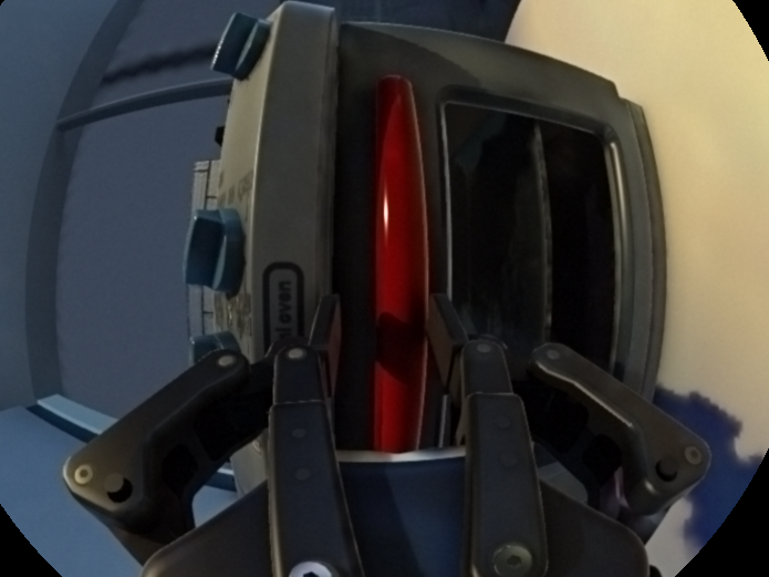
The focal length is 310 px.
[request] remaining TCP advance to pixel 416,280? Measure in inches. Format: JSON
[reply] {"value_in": 0.2}
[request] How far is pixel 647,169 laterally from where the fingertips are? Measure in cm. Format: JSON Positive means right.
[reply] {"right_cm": 24.8}
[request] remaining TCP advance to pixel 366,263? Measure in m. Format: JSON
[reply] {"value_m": 0.035}
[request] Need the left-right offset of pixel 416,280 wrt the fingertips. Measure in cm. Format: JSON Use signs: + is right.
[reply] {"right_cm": 1.4}
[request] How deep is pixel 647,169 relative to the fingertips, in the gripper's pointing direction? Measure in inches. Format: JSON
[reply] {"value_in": 3.7}
